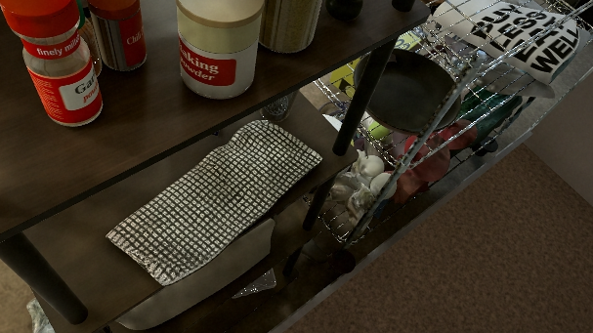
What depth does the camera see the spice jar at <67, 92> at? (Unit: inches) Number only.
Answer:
15.3
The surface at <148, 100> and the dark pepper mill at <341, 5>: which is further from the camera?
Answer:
dark pepper mill at <341, 5>
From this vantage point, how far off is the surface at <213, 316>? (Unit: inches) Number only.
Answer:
54.0
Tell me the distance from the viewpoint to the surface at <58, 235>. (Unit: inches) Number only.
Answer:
28.4
